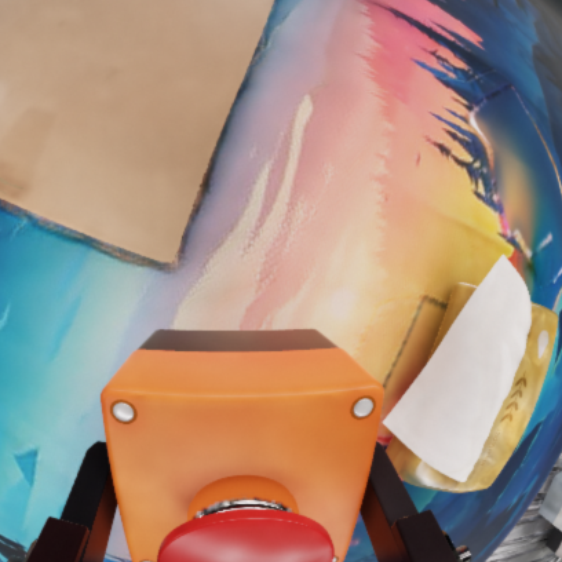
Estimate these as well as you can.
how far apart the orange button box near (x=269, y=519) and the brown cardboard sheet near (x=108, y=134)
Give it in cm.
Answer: 20
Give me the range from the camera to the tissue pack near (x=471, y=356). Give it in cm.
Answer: 17
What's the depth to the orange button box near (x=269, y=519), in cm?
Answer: 5
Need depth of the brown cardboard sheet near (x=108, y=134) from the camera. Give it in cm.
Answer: 16
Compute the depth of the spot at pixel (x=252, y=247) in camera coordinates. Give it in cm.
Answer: 19
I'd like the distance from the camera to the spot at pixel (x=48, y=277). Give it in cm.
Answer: 17
